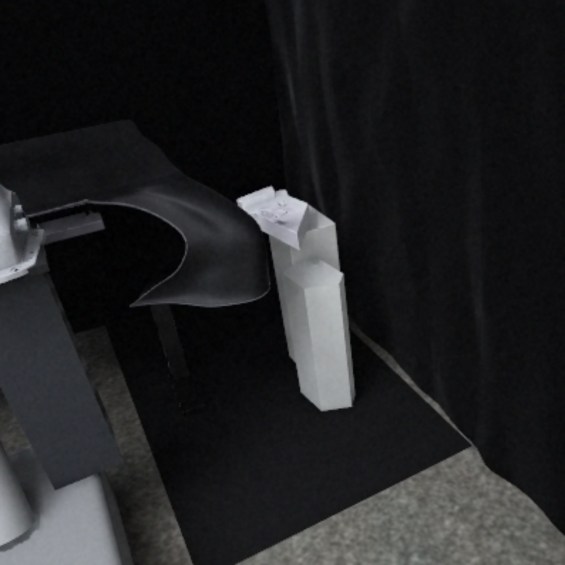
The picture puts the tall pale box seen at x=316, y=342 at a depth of 1.54 metres.
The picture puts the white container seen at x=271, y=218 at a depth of 1.54 metres.
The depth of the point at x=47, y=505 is 1.19 metres.
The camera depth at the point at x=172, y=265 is 1.31 metres.
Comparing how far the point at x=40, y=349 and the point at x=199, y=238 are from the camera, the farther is the point at x=199, y=238.
